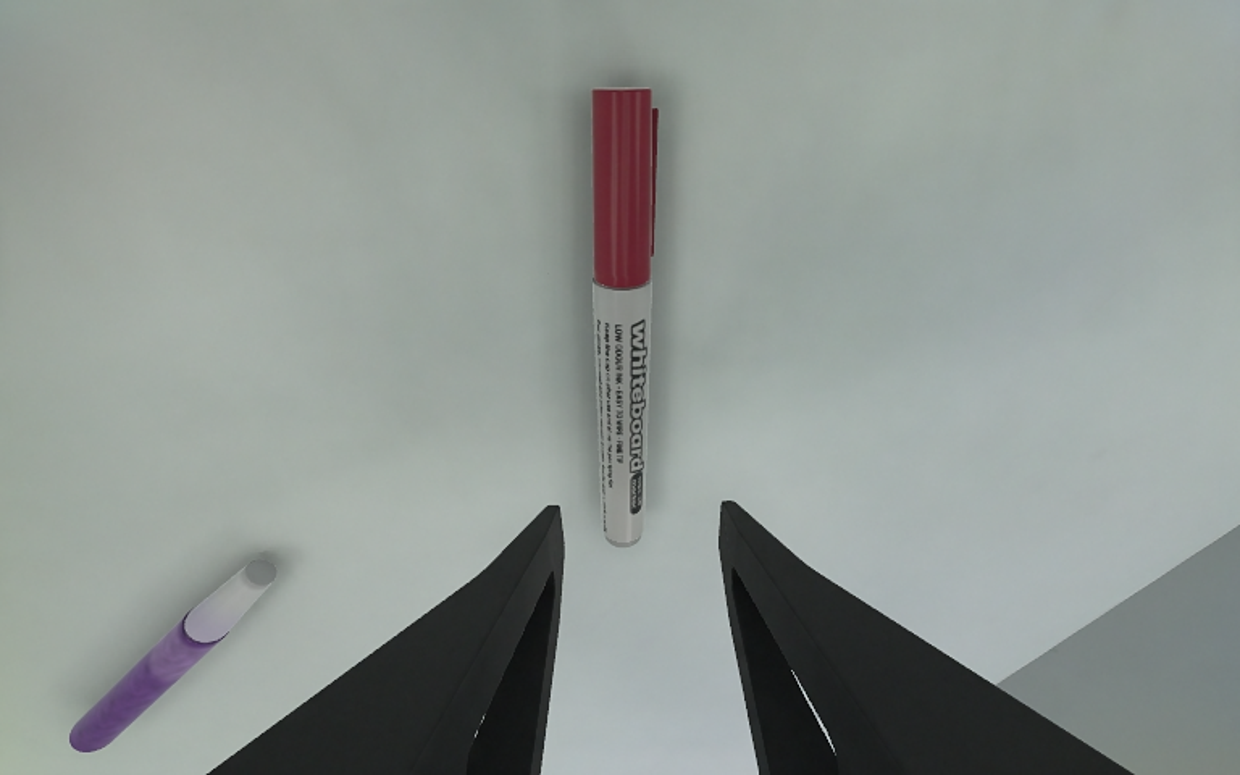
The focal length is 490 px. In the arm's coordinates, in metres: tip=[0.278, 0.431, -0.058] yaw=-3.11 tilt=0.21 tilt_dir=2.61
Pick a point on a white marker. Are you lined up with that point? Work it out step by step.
White marker: pixel (619, 401)
Going straight down, the gripper lands at: (612, 419)
Gap right in the picture ≈ 0.002 m
Gap up in the picture ≈ 0.007 m
Picture right, in the arm's axes = (cos(yaw), sin(yaw)) = (cos(-3.11), sin(-3.11)) = (-1.000, -0.032)
Picture up, in the arm's axes = (-sin(yaw), cos(yaw)) = (0.032, -1.000)
Move = gap right × picture right + gap up × picture up = 0.002 × (-1.000, -0.032) + 0.007 × (0.032, -1.000) = (-0.002, -0.007) m
Target = tip + move = (0.278, 0.431) + (-0.002, -0.007) = (0.276, 0.424) m
Length of the move = √((-0.002)² + (-0.007)²) = 0.007 m
Lined up (within 0.02 m)? 0.007 < 0.02, so yes
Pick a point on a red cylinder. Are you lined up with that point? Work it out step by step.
Red cylinder: pixel (625, 152)
Going straight down, the gripper lands at: (612, 419)
Gap right in the picture ≈ 0.006 m
Gap up in the picture ≈ 0.074 m
Picture right, in the arm's axes = (cos(yaw), sin(yaw)) = (cos(-3.11), sin(-3.11)) = (-1.000, -0.032)
Picture up, in the arm's axes = (-sin(yaw), cos(yaw)) = (0.032, -1.000)
Move = gap right × picture right + gap up × picture up = 0.006 × (-1.000, -0.032) + 0.074 × (0.032, -1.000) = (-0.004, -0.074) m
Target = tip + move = (0.278, 0.431) + (-0.004, -0.074) = (0.274, 0.357) m
Length of the move = √((-0.004)² + (-0.074)²) = 0.074 m
Lined up (within 0.02 m)? 0.074 ≥ 0.02, so no
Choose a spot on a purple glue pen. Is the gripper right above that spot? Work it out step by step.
Purple glue pen: pixel (121, 699)
Going straight down, the gripper lands at: (612, 419)
Gap right in the picture ≈ -0.191 m
Gap up in the picture ≈ -0.099 m
Picture right, in the arm's axes = (cos(yaw), sin(yaw)) = (cos(-3.11), sin(-3.11)) = (-1.000, -0.032)
Picture up, in the arm's axes = (-sin(yaw), cos(yaw)) = (0.032, -1.000)
Move = gap right × picture right + gap up × picture up = -0.191 × (-1.000, -0.032) + (-0.099) × (0.032, -1.000) = (0.188, 0.105) m
Target = tip + move = (0.278, 0.431) + (0.188, 0.105) = (0.466, 0.536) m
Length of the move = √(0.188² + 0.105²) = 0.215 m
Lined up (within 0.02 m)? 0.215 ≥ 0.02, so no
